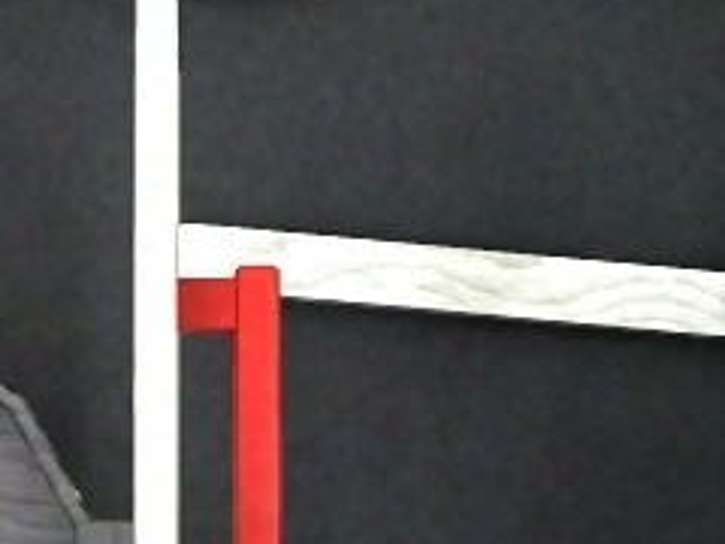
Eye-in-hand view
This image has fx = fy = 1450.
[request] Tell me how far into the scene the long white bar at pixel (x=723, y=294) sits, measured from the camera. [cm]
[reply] 37.5 cm, roughly.
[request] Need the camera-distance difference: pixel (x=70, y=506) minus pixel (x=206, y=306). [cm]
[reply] Roughly 7.0 cm farther from the camera.
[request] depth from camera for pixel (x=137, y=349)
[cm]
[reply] Its depth is about 20.6 cm.
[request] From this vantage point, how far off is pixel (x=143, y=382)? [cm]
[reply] The depth is 20.5 cm.
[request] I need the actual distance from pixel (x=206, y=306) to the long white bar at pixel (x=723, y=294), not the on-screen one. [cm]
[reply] About 19.0 cm, straight-line.
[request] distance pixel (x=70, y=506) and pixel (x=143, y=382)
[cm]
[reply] They're about 9.8 cm apart.
